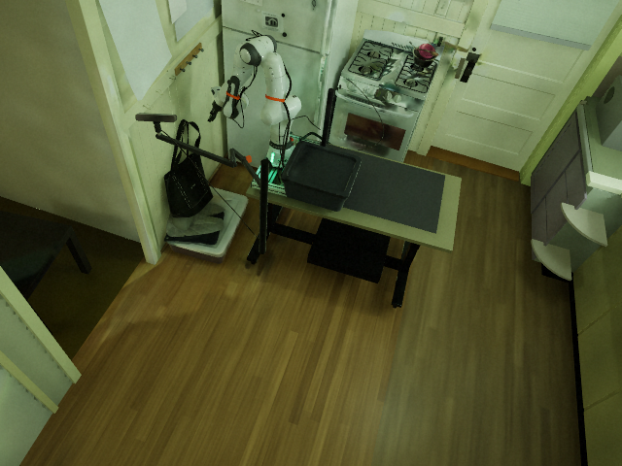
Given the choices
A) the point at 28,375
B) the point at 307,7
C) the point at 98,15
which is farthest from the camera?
the point at 307,7

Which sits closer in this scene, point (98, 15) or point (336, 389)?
point (98, 15)

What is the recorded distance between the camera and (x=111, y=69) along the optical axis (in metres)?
2.001

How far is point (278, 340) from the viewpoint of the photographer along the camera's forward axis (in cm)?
283.8

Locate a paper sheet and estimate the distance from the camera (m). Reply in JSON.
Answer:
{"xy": [190, 15], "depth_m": 2.533}

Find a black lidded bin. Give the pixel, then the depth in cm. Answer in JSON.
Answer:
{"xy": [311, 169], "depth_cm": 251.9}

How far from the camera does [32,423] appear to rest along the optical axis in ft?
7.472

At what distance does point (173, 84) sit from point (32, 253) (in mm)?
1237

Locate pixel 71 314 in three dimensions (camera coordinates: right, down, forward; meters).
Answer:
(-1.484, 0.503, 2.796)

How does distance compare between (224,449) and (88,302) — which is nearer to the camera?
(224,449)

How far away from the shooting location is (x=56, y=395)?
242.2 centimetres

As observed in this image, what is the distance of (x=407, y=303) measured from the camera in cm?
311.1

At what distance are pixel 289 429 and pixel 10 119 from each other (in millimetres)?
2372

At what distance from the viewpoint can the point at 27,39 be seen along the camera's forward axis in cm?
209.9

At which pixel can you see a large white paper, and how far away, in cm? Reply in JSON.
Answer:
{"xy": [142, 43], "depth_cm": 211.5}

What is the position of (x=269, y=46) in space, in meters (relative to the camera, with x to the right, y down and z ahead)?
(-0.210, -0.949, 2.290)

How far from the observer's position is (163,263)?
309.5 centimetres

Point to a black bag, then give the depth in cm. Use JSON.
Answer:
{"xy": [198, 194], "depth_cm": 311.3}

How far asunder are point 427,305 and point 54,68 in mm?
2593

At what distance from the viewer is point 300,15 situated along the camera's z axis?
104.69 inches

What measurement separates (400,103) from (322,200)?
3.675 feet
